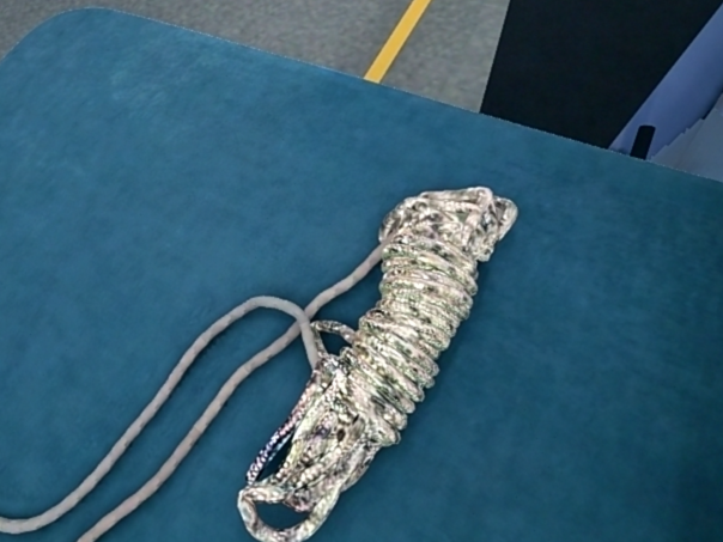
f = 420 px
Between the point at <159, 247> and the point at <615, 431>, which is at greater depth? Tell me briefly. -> It's the point at <159, 247>.
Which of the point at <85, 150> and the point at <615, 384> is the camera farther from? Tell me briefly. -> The point at <85, 150>, I'd say.
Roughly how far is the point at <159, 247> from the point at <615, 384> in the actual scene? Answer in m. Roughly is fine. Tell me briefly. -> Roughly 0.26 m in a straight line.
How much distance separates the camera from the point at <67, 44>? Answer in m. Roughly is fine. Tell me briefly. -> Roughly 0.32 m from the viewpoint.
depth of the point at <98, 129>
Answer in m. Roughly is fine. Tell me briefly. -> 0.29 m or so.
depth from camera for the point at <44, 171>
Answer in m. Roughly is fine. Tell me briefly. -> I'd say 0.28 m.
